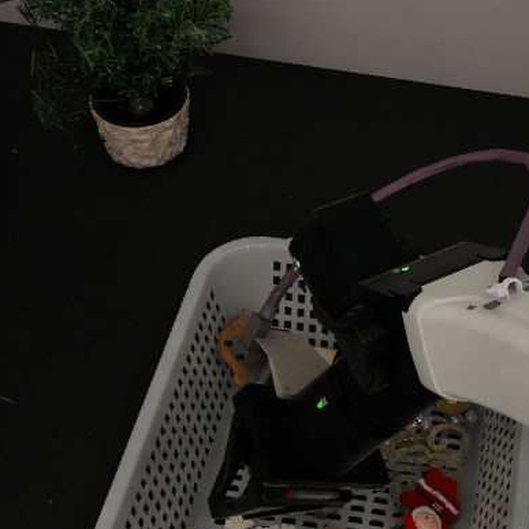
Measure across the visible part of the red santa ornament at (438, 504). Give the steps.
Actual span ≈ 3.6 cm
Opposite edges: (411, 508), (457, 503)
Apparent span = √((457 - 411)² + (508 - 503)²) = 46 px
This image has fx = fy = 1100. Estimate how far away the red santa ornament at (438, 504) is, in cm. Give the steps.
Distance = focal length × actual span / apparent span = 1100 × 3.6 / 46 = 86.1 cm
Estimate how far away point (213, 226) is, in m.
1.022
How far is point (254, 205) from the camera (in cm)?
104.4
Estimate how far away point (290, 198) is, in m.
1.052
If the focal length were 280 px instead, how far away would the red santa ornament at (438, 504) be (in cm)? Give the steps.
Distance = focal length × actual span / apparent span = 280 × 3.6 / 46 = 21.9 cm
